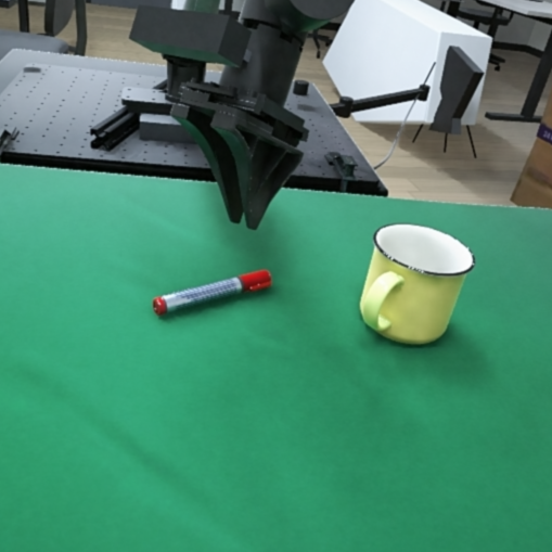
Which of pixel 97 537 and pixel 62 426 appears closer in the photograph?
pixel 97 537

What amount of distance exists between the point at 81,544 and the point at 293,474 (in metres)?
0.147

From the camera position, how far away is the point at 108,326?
536 millimetres

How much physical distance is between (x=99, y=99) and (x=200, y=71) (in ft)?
0.793

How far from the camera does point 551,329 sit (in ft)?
2.104

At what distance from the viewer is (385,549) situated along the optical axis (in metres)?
0.389

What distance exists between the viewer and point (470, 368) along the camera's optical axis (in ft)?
1.850

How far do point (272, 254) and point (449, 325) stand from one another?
208 millimetres

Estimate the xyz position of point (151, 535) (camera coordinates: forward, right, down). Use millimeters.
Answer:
(373, -77, 160)

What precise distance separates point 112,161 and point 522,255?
0.573 metres

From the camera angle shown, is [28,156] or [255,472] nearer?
[255,472]

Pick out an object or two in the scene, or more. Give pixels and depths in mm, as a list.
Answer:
- yellow mug [433,268]: 612 mm
- red marker cap [254,281]: 608 mm

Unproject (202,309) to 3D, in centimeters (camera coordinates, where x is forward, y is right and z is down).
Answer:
(57.8, -7.1, 3.2)

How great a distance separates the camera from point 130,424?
0.445 m

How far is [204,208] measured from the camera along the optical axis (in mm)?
759

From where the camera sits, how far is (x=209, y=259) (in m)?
0.657

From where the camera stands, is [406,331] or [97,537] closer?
[97,537]

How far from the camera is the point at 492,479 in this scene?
45.3 centimetres
